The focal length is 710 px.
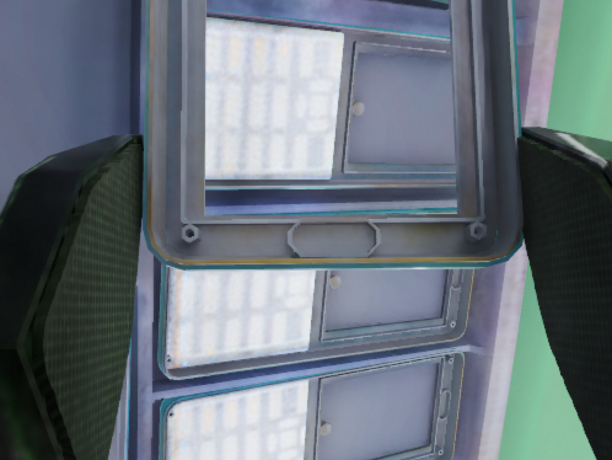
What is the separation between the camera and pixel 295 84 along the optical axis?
9.31 inches

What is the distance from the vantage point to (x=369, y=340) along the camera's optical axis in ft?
0.918

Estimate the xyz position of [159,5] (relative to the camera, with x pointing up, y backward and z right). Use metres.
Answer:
(0.034, -0.108, -0.022)

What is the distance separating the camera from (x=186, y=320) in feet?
0.779

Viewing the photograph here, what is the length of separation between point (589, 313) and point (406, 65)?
0.631 feet

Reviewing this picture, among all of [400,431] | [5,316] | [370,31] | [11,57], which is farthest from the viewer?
[400,431]

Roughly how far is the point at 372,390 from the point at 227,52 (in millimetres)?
148

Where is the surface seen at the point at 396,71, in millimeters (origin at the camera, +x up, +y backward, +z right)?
(58, -259, 33)

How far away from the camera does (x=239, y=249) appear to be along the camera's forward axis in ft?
0.352

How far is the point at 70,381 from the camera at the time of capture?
0.224 feet

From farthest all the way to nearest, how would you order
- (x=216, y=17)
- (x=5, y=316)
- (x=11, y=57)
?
(x=216, y=17) > (x=11, y=57) > (x=5, y=316)

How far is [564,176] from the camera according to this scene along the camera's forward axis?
0.087 metres

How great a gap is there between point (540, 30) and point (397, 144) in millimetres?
68

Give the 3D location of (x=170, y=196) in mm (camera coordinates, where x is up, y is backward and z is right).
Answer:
(5, -108, -21)

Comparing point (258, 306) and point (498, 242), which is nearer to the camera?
point (498, 242)

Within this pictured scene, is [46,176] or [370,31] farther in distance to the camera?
[370,31]

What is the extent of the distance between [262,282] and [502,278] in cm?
10.2

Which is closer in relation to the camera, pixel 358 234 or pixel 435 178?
pixel 358 234

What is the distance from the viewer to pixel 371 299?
279 mm

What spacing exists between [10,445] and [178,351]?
6.90 inches

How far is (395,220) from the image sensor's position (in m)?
0.107

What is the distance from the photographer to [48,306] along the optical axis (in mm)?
63
